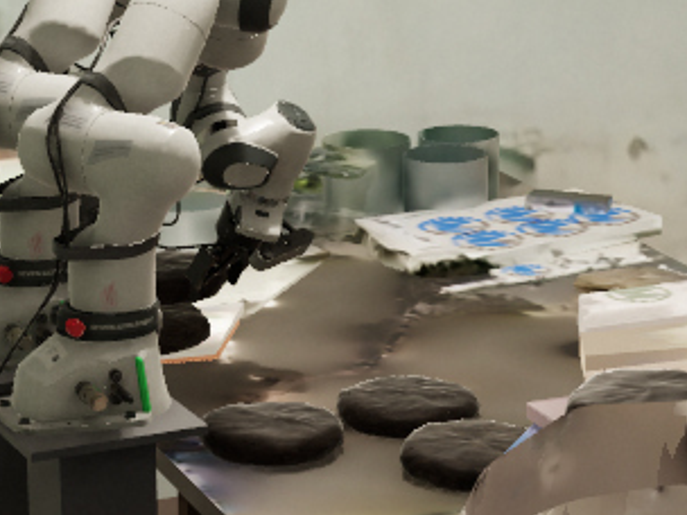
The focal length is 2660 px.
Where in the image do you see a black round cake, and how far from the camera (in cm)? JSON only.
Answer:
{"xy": [310, 432], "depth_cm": 373.9}

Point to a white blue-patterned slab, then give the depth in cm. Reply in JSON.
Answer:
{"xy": [484, 242], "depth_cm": 475.3}

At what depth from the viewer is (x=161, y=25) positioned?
3364 millimetres

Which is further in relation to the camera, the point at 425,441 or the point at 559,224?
the point at 559,224

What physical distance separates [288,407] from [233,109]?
17.33 inches

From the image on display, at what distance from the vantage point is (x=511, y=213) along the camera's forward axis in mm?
4945

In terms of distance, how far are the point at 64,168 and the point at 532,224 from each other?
1.686 meters

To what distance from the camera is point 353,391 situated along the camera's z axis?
3.925 m

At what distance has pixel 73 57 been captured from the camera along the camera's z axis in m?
3.630

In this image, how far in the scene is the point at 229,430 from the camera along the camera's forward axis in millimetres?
3747

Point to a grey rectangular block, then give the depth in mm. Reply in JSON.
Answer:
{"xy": [563, 202], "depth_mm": 4941}

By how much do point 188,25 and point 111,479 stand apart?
585 mm

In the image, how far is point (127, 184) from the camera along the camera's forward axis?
3.282m

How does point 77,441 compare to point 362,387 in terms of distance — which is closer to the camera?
point 77,441

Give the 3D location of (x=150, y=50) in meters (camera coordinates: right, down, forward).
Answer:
(-0.243, -0.260, 3.350)

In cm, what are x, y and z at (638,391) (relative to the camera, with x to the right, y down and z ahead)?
(36.5, 16.6, 330.8)

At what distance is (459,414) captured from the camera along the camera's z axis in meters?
3.846

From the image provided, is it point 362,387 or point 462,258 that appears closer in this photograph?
point 362,387

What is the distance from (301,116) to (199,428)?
2.227 ft

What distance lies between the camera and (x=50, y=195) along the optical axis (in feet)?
11.720
